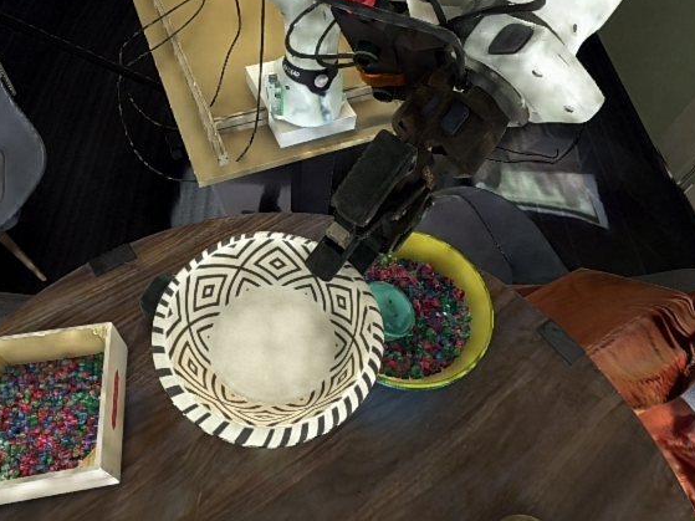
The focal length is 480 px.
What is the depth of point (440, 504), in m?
0.441
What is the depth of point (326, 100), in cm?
106.0
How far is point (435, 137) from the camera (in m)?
0.325
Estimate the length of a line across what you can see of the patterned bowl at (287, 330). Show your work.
Physical size ≈ 14.7 cm
Edges: (171, 281), (362, 400)
Apparent size = √((362 - 171)² + (400 - 281)²) = 225 px
